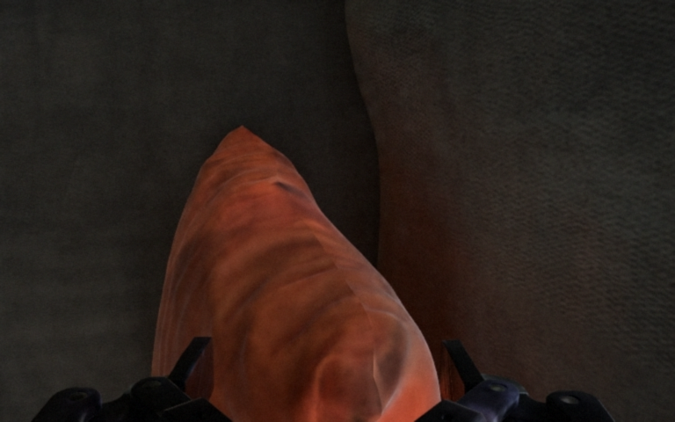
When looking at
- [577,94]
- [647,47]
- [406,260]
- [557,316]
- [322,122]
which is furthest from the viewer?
[322,122]

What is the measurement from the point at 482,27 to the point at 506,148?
0.070 meters

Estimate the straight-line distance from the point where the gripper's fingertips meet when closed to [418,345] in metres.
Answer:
0.046

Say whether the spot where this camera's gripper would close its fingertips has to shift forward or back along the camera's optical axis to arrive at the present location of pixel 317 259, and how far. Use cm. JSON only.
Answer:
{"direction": "forward", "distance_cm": 6.4}

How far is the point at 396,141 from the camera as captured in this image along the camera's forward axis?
38.3 centimetres

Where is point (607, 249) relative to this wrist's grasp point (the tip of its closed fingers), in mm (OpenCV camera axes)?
(120, -39, 15)

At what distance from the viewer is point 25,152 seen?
1.754ft

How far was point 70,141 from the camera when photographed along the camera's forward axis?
53.5 cm

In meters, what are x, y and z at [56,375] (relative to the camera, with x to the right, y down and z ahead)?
(-0.304, 0.178, 0.560)

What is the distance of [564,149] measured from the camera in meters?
0.236

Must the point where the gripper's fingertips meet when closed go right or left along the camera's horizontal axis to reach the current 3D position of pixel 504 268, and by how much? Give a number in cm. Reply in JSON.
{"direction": "right", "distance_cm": 9.3}

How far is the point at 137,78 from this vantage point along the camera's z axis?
1.707ft

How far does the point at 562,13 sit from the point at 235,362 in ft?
0.729

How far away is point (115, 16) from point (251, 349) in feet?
1.394

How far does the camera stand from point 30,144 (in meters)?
0.534

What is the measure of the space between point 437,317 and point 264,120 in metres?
0.273

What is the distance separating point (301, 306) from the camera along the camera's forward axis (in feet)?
0.778

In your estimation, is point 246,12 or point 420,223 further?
point 246,12

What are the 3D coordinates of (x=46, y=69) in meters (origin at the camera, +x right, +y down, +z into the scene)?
(-0.293, -0.143, 0.520)

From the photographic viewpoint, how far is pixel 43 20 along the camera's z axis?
1.704ft

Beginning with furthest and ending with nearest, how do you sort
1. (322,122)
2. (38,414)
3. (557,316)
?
(322,122) → (557,316) → (38,414)

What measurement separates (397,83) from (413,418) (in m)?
0.226

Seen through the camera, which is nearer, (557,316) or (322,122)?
(557,316)

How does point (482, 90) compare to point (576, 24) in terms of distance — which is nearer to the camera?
point (576, 24)

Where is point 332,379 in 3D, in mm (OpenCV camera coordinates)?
(-2, 62, 191)

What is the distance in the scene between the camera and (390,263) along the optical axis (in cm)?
45.5

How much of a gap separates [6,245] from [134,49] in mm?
251
